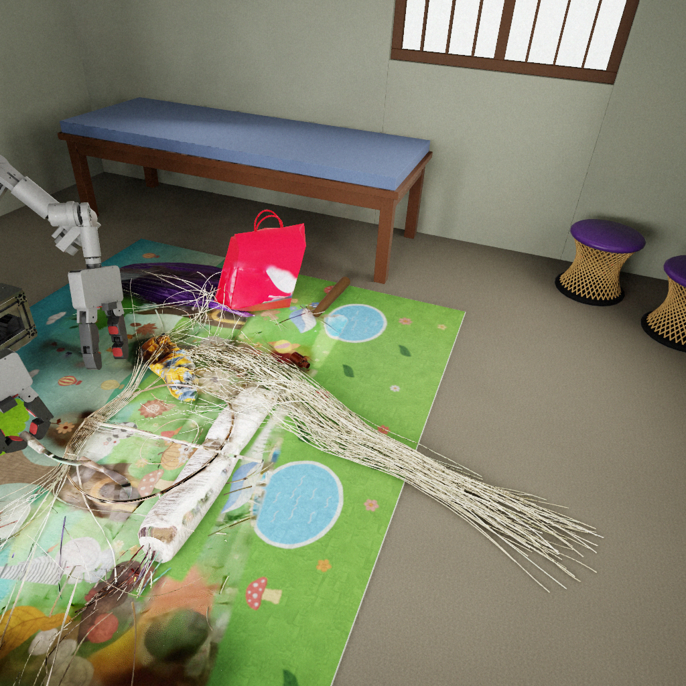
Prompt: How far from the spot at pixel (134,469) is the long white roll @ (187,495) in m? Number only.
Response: 0.28

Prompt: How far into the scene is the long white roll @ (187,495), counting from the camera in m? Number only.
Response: 1.57

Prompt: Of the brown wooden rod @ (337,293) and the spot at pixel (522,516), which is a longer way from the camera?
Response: brown wooden rod @ (337,293)

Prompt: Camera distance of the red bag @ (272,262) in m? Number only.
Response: 2.36

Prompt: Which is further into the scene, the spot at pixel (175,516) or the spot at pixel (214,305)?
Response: spot at pixel (214,305)

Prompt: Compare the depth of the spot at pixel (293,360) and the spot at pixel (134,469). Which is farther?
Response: spot at pixel (293,360)

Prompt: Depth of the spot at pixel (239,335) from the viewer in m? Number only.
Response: 2.34

